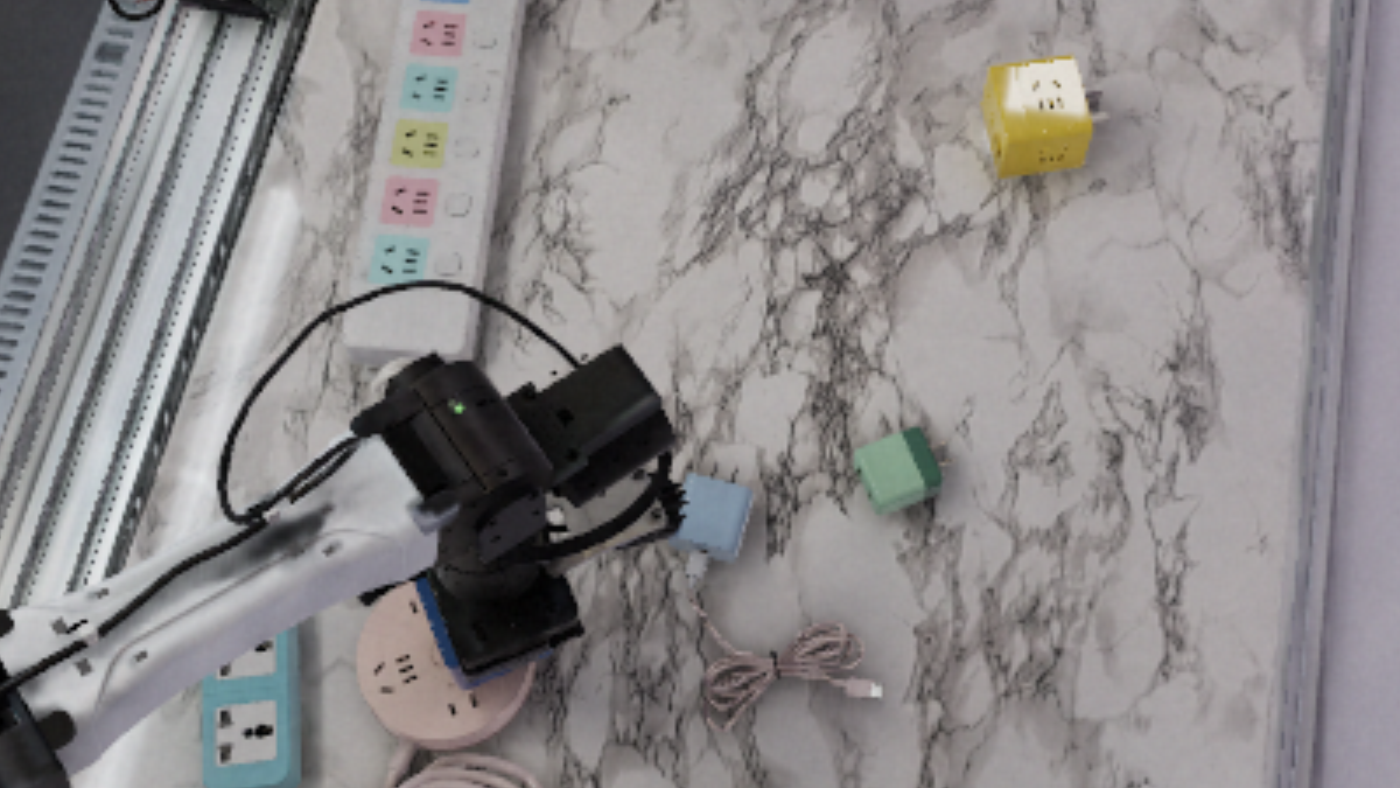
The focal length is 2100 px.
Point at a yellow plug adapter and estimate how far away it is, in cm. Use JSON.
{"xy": [1048, 106], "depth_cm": 138.9}
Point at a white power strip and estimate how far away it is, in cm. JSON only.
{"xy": [432, 201], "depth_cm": 136.0}
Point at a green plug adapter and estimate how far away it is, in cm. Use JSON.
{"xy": [897, 457], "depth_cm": 131.0}
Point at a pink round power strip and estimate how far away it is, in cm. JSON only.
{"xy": [442, 709], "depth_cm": 122.2}
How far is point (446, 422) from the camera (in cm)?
95.4
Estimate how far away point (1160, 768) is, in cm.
126.5
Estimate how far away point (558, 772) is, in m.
1.24
